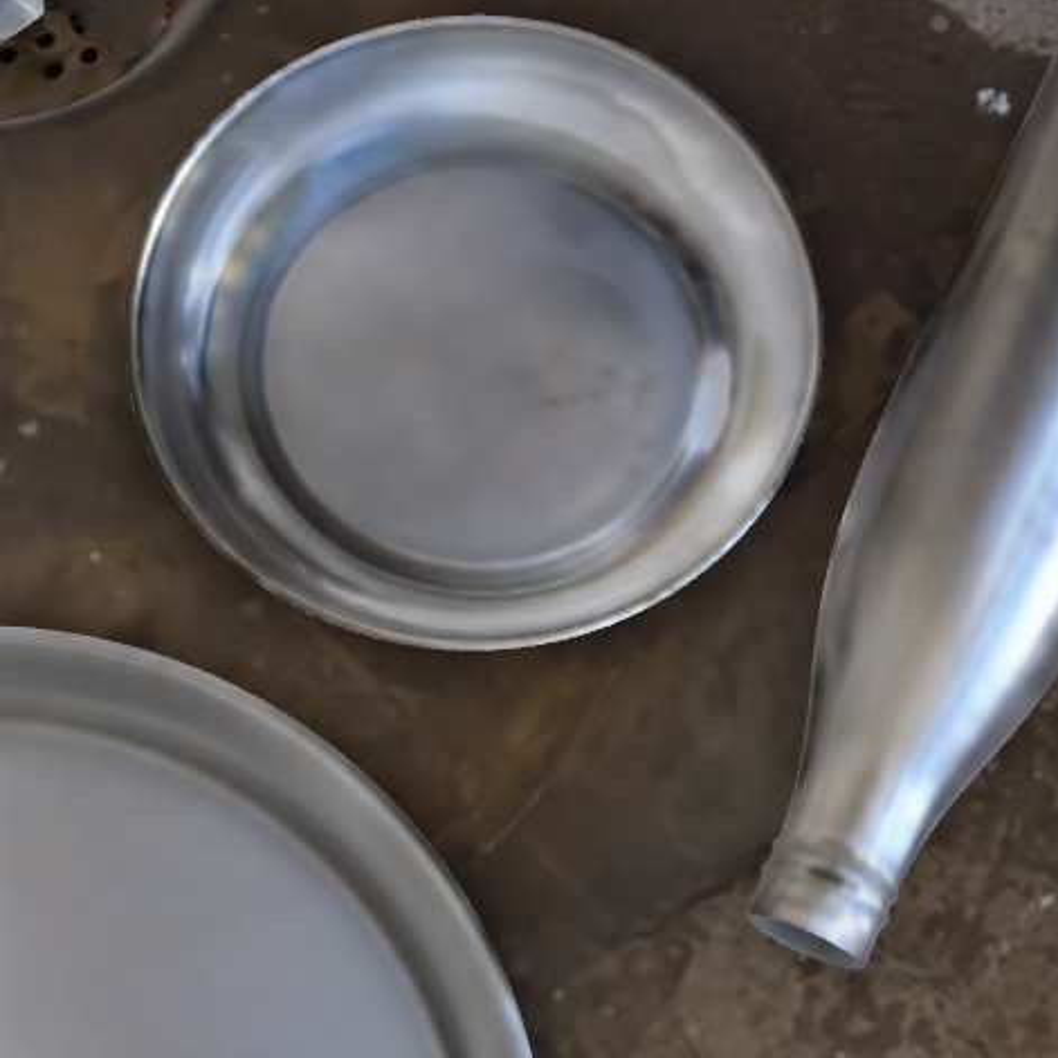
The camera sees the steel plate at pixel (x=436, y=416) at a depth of 75.0 cm.
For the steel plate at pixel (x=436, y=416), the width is 17.9 cm.
